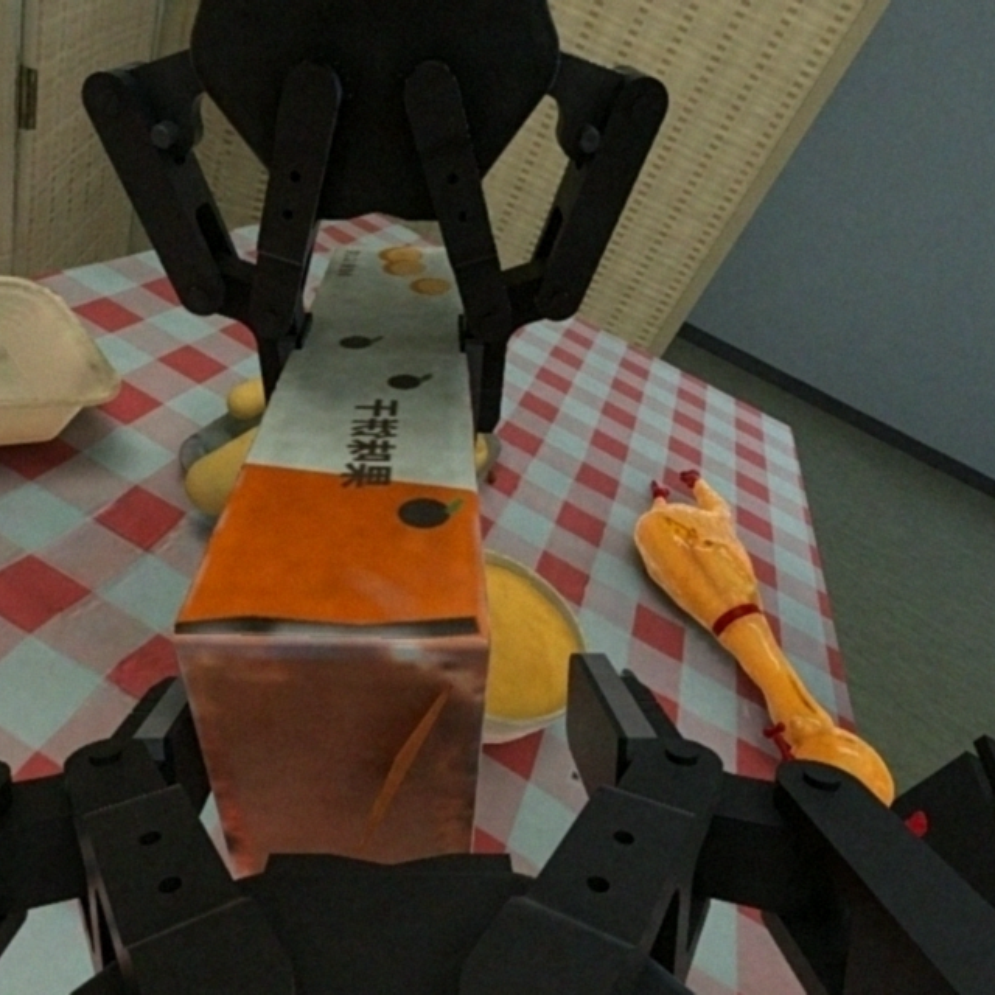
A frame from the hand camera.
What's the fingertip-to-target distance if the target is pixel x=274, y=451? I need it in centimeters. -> My estimate: 5.9 cm.
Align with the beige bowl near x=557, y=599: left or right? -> Right, that's it.
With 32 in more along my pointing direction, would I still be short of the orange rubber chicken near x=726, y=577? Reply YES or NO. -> NO
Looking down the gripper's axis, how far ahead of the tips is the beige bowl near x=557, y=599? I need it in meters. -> About 0.247 m, forward only.
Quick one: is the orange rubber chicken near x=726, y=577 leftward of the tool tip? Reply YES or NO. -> NO
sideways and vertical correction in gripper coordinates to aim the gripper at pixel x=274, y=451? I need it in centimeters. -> Move the gripper 2.7 cm left and 5.2 cm up.
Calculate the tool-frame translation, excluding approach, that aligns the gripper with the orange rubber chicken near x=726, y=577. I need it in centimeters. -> Shift 22.3 cm right and 8.4 cm down.
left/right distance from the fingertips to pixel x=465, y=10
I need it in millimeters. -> Around 14 mm right.
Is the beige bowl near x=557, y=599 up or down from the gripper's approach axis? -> The gripper should go down.
